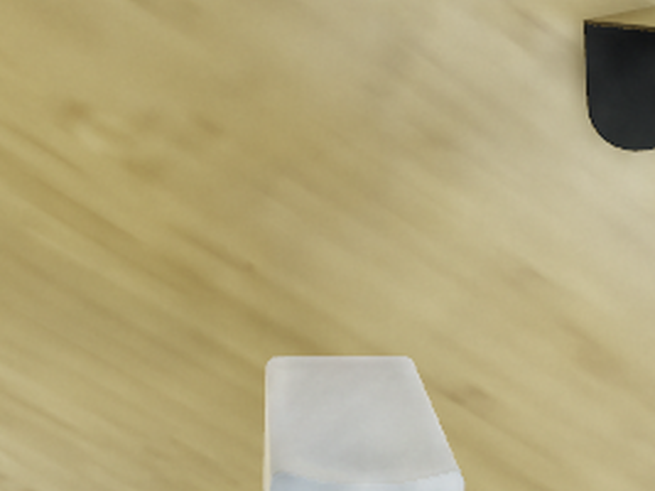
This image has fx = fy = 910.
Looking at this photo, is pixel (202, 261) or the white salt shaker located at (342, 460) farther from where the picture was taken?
Pixel (202, 261)
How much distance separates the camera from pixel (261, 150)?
25.5 centimeters
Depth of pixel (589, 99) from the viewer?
26.2 centimeters
